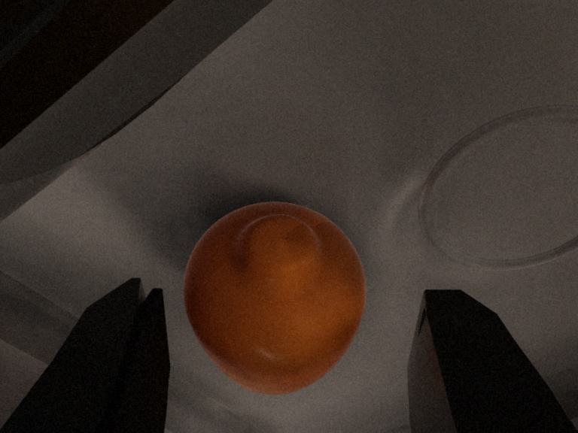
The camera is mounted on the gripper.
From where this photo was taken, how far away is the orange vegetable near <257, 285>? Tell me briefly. Roughly 8 centimetres from the viewpoint.
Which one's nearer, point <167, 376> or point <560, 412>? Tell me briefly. Looks like point <560, 412>.
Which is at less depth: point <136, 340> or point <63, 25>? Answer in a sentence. Point <136, 340> is nearer.
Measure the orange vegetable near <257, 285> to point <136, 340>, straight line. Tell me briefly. roughly 2 centimetres
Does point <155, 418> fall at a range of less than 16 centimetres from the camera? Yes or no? yes
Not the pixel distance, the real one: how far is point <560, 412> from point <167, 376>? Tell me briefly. 7 centimetres
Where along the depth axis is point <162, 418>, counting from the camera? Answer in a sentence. Its depth is about 10 centimetres.
